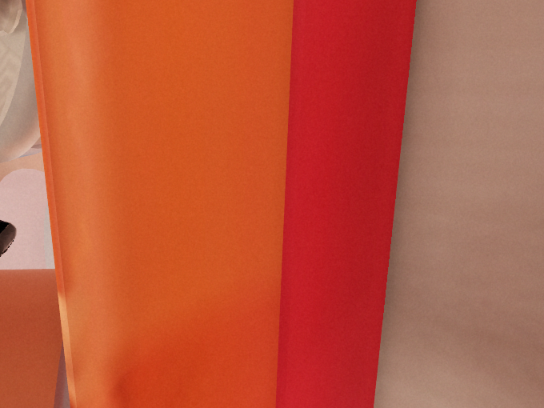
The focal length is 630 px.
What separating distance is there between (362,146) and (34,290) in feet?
0.254

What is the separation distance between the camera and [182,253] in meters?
0.117

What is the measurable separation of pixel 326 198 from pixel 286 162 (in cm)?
1.4

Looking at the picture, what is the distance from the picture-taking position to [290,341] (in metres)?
0.144

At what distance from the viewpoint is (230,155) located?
118mm

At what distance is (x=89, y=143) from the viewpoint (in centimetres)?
9.5

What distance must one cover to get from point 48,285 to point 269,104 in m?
0.060

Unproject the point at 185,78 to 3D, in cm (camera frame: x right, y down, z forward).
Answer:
(-1.5, -2.1, 10.5)

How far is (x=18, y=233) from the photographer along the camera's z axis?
23.5 centimetres

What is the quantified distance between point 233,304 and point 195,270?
15mm

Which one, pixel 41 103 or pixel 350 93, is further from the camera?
pixel 350 93

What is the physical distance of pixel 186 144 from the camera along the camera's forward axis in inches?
4.32

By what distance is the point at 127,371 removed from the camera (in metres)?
0.114

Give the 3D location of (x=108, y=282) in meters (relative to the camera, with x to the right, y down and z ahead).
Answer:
(-0.028, 0.013, 0.105)

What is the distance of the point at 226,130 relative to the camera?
0.116 m

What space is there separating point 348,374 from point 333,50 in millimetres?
87

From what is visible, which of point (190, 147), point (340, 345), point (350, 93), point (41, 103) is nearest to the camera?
point (41, 103)

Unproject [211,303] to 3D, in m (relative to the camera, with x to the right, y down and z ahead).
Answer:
(-0.012, 0.020, 0.127)

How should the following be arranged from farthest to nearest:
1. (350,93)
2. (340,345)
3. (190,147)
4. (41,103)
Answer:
(340,345) > (350,93) > (190,147) > (41,103)

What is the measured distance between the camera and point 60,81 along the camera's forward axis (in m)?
0.088

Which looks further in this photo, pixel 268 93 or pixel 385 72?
pixel 385 72

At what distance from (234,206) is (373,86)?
4.3cm
